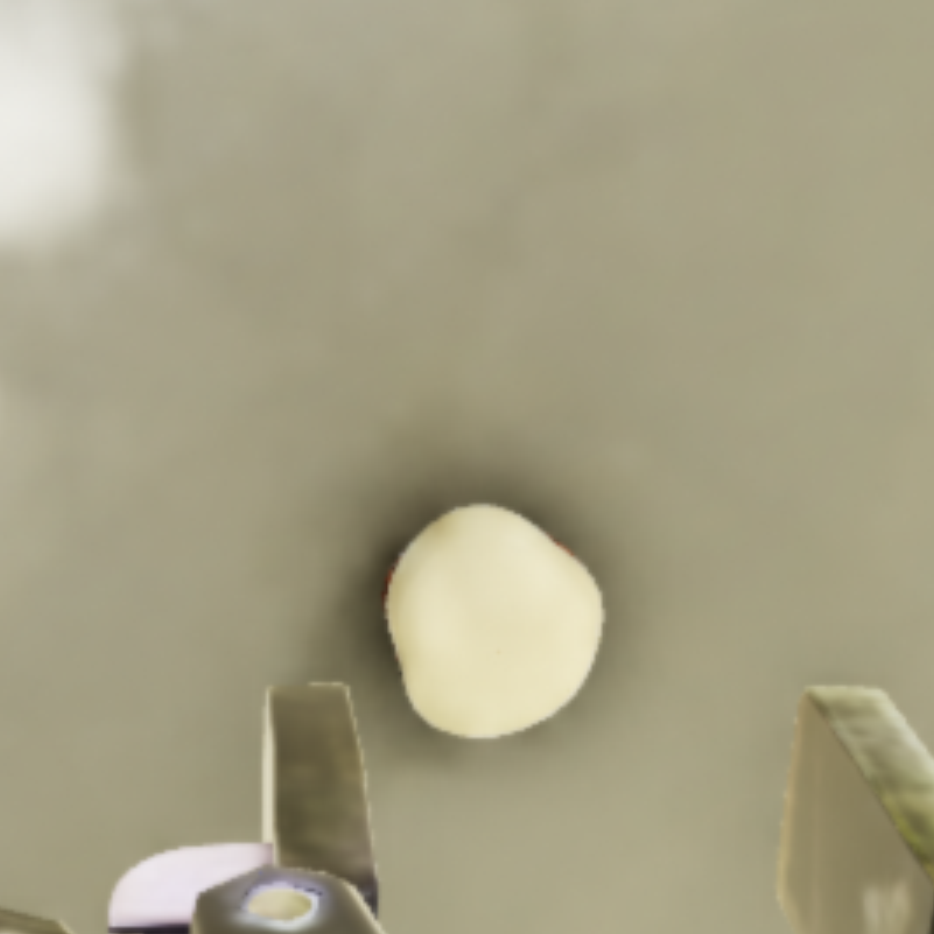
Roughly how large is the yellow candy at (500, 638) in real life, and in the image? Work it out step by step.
Real size ≈ 2.4 cm
Edges: (409, 547), (564, 703)
Size in pixels = sqrt((564 - 409)^2 + (703 - 547)^2) = 220 px
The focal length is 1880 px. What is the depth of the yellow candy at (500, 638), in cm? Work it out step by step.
Depth = focal length * real size / size in pixels = 1880 * 2.4 / 220 = 20.5 cm
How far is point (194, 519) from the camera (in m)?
0.21
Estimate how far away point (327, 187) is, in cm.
19.2
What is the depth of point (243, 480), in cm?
20.4
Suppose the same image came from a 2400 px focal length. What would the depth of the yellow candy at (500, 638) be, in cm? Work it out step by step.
Depth = focal length * real size / size in pixels = 2400 * 2.4 / 220 = 26.2 cm
